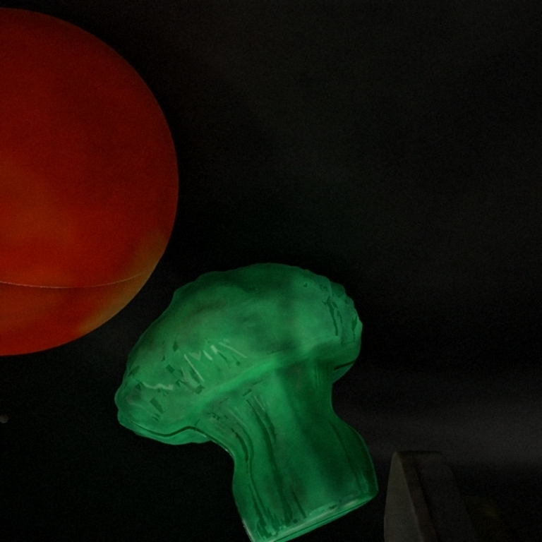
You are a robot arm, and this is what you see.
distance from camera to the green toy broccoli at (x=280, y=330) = 0.102 meters
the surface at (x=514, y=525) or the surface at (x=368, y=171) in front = the surface at (x=368, y=171)
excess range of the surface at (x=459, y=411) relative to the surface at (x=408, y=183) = 0.045 meters
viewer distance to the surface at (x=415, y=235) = 0.118 meters
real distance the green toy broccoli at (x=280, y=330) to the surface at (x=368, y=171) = 0.037 meters
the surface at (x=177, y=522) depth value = 0.144 meters
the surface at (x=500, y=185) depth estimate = 0.105 meters
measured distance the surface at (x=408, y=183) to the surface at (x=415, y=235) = 0.014 meters
